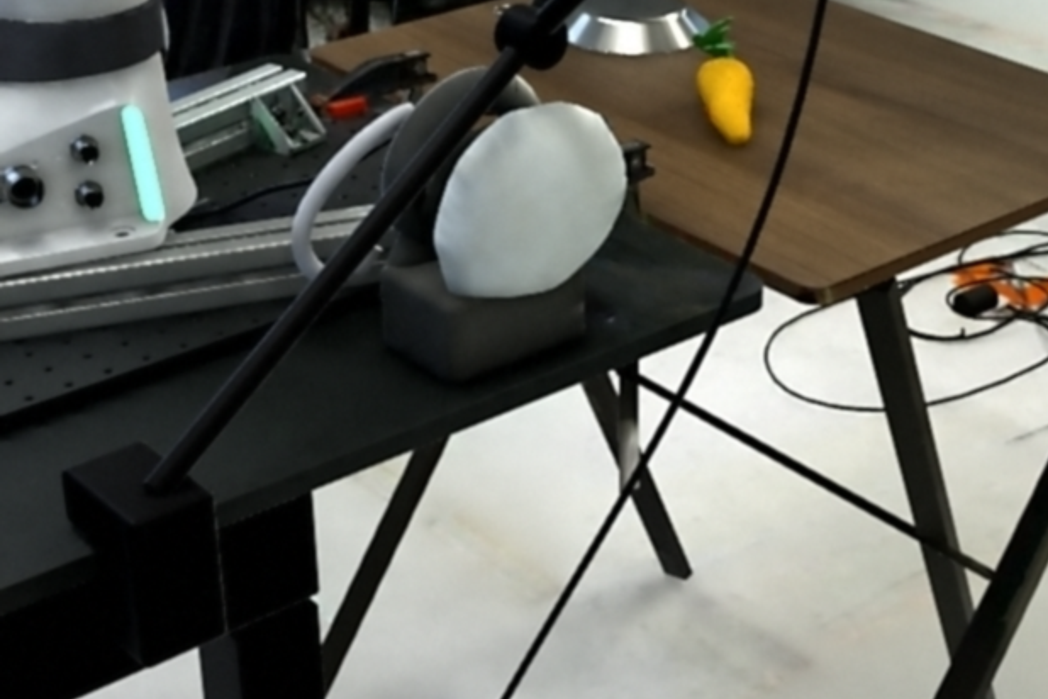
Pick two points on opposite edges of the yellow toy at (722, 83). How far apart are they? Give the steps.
Physical span ≈ 4.3 cm
Edge pixels: (699, 90), (750, 76)
Span in the image = √((750 − 699)² + (90 − 76)²) = 53 px
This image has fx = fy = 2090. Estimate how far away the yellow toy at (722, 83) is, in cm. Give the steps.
Distance from the camera = focal length × physical span / span in the image = 2090 × 4.3 / 53 = 169.6 cm
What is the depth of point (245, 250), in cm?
130.7
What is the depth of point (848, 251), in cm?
144.6
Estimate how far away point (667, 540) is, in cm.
228.0
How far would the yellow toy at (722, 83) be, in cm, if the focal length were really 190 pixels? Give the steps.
Distance from the camera = focal length × physical span / span in the image = 190 × 4.3 / 53 = 15.4 cm
